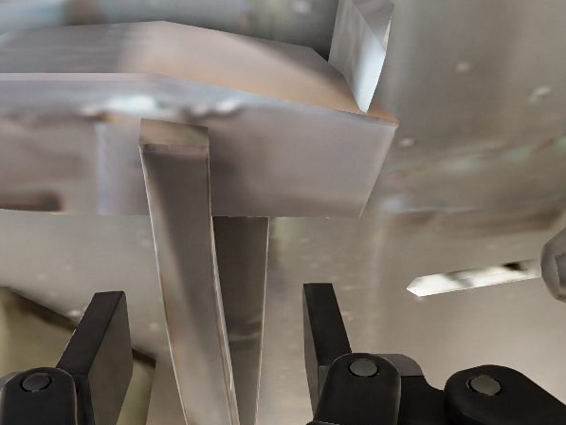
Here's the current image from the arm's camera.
lens-to-spot at (246, 414) distance:
259 mm
the spot at (118, 272) depth value:
221 mm
which nearer the spot at (126, 132) vs the spot at (453, 389):
the spot at (453, 389)
